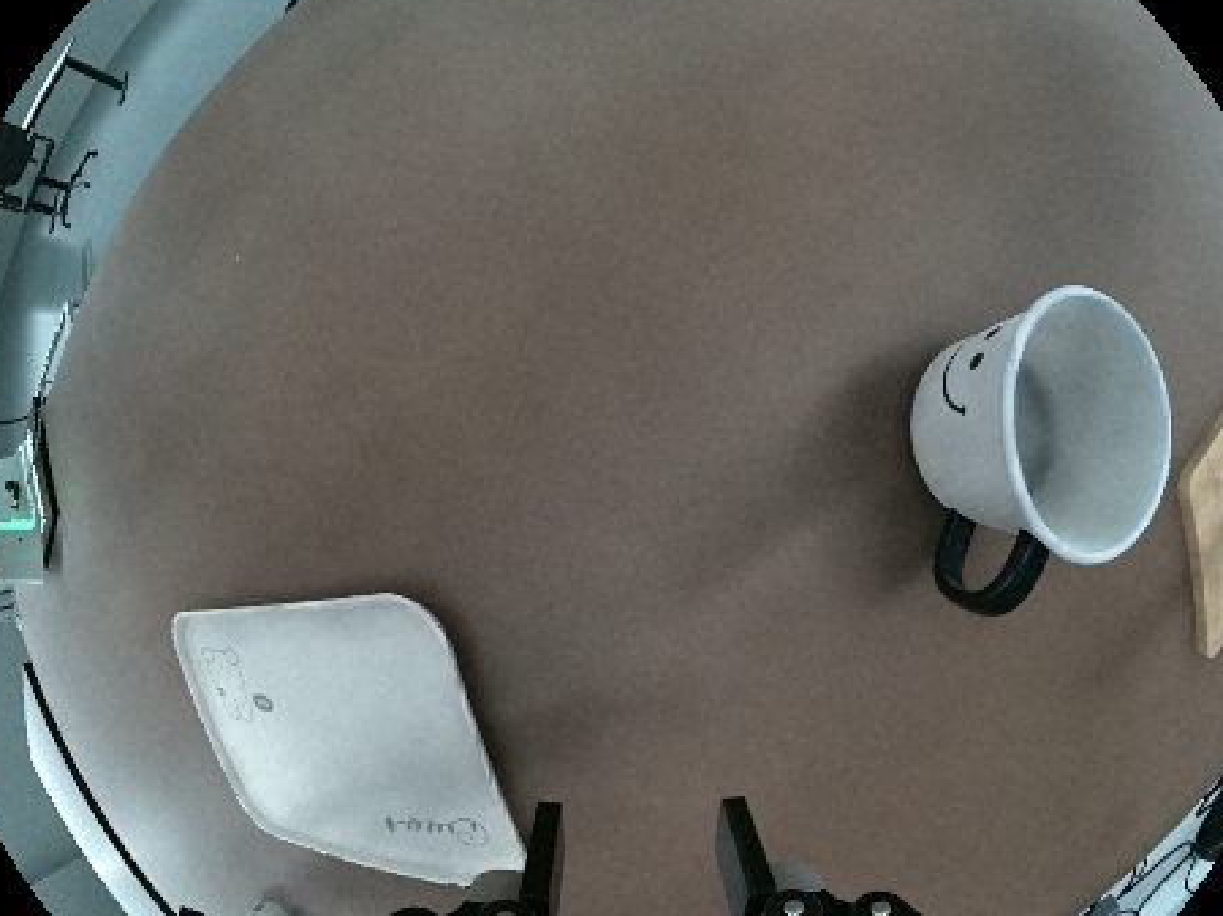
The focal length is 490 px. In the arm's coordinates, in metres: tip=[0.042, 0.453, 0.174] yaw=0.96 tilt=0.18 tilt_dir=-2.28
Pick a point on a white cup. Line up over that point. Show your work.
White cup: pixel (1091, 430)
Where the gripper would land: (670, 666)
Error right in the picture ≈ 0.195 m
Error up in the picture ≈ 0.118 m
Picture right, in the arm's axes = (cos(yaw), sin(yaw)) = (cos(0.96), sin(0.96)) = (0.574, 0.819)
Picture up, in the arm's axes = (-sin(yaw), cos(yaw)) = (-0.819, 0.574)
Move = error right × picture right + error up × picture up = 0.195 × (0.574, 0.819) + 0.118 × (-0.819, 0.574) = (0.015, 0.227) m
New position = tip + move = (0.042, 0.453) + (0.015, 0.227) = (0.057, 0.680) m
Length of the move = √(0.015² + 0.227²) = 0.227 m
Lined up before the move (within 0.02 m)? 0.227 ≥ 0.02, so no
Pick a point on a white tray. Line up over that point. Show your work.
White tray: pixel (395, 737)
Where the gripper would land: (670, 666)
Error right in the picture ≈ -0.166 m
Error up in the picture ≈ -0.071 m
Picture right, in the arm's axes = (cos(yaw), sin(yaw)) = (cos(0.96), sin(0.96)) = (0.574, 0.819)
Picture up, in the arm's axes = (-sin(yaw), cos(yaw)) = (-0.819, 0.574)
Move = error right × picture right + error up × picture up = -0.166 × (0.574, 0.819) + (-0.071) × (-0.819, 0.574) = (-0.037, -0.177) m
New position = tip + move = (0.042, 0.453) + (-0.037, -0.177) = (0.005, 0.276) m
Length of the move = √((-0.037)² + (-0.177)²) = 0.181 m
Lined up before the move (within 0.02 m)? 0.181 ≥ 0.02, so no
